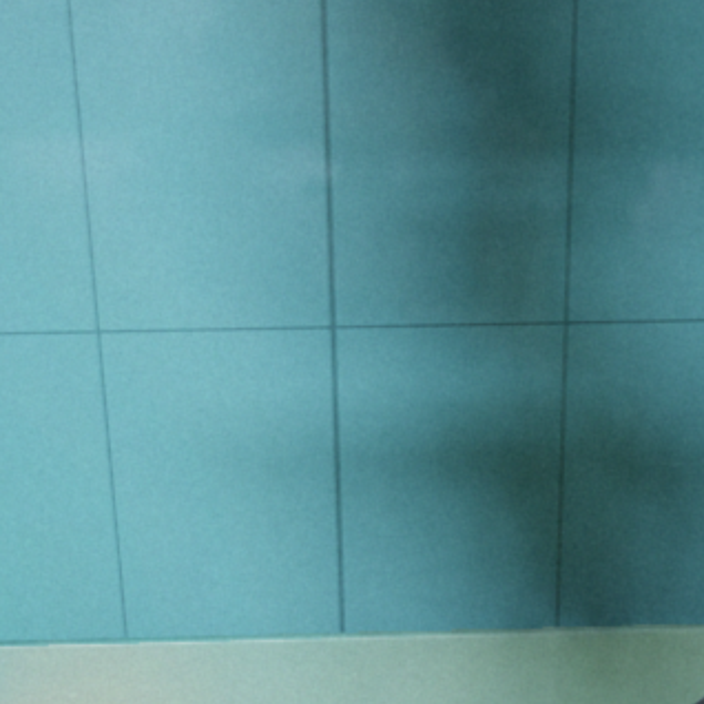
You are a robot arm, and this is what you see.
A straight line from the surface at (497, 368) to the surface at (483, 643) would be 16.7 cm long.
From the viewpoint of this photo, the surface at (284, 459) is 82.9 cm away.
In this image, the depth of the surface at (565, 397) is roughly 81.6 cm.
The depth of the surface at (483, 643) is 85.9 cm.
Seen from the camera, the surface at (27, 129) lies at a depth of 77.2 cm.
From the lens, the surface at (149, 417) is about 82.2 cm away.
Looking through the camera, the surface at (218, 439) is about 82.6 cm away.
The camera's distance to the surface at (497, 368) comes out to 81.1 cm.
